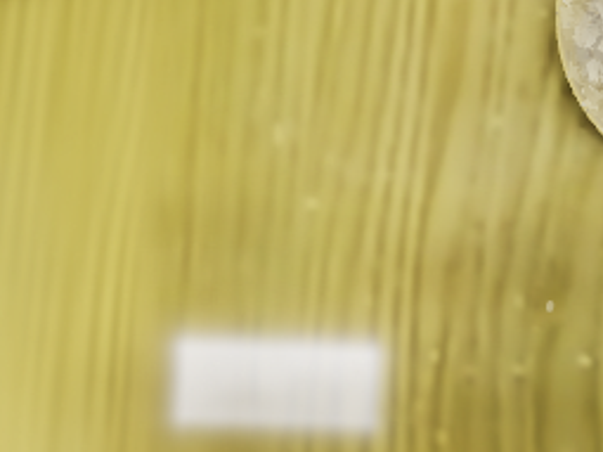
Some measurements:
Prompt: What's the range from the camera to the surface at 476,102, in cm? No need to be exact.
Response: 23

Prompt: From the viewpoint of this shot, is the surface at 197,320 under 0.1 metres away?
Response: No.

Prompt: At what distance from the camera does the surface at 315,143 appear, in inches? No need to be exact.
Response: 9

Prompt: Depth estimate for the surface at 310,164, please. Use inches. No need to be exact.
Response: 9

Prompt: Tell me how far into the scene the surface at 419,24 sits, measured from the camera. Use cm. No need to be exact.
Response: 24

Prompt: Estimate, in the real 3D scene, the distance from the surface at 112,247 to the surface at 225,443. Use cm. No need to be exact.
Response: 6

